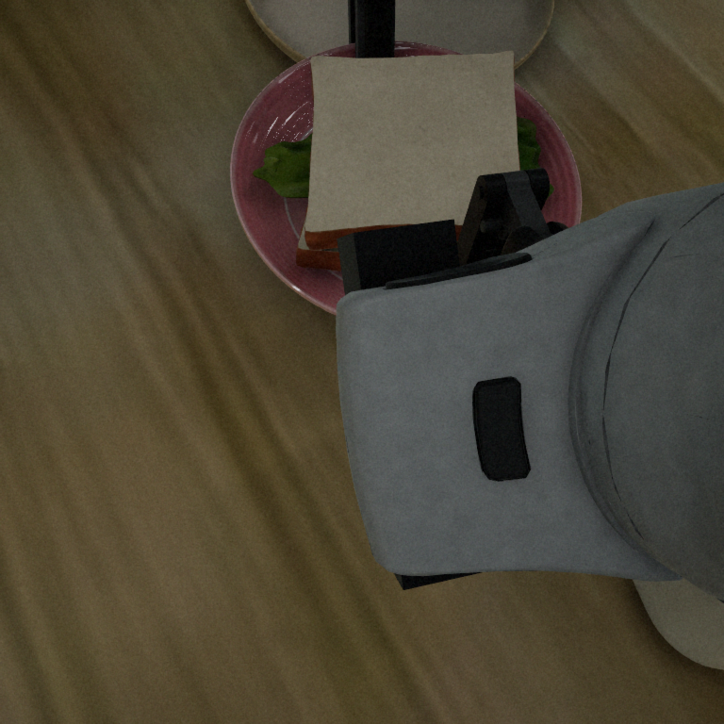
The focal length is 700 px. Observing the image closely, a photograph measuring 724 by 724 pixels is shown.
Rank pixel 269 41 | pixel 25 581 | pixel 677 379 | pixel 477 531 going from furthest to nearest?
1. pixel 269 41
2. pixel 25 581
3. pixel 477 531
4. pixel 677 379

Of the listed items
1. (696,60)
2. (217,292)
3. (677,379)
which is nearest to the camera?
(677,379)

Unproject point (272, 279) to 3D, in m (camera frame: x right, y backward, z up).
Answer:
(-0.052, -0.410, 0.048)

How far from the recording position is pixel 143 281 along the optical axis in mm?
400

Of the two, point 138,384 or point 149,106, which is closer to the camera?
point 138,384

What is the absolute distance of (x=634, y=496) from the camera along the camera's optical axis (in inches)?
5.07

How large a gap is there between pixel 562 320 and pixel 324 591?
24.2 cm

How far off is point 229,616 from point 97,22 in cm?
39.3

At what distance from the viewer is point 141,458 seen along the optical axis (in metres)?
0.36

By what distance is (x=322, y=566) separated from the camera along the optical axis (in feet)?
1.14

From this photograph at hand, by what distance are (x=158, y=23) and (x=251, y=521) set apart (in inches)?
13.62

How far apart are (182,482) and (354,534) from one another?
0.299 ft

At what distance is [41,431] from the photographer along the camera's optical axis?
359 mm

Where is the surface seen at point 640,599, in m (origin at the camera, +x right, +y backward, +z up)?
(0.142, -0.359, -0.121)

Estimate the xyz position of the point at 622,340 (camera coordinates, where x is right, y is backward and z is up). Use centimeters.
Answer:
(4.7, -12.8, 0.4)

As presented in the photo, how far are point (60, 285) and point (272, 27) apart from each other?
0.23 metres

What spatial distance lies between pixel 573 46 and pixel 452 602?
1.327ft

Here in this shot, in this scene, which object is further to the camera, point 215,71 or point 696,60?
point 696,60

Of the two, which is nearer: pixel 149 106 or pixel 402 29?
pixel 149 106

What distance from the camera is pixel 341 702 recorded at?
324mm

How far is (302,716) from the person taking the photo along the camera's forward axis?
0.32 metres

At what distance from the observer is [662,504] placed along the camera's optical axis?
12.3 centimetres

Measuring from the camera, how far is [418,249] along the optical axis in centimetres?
16.9
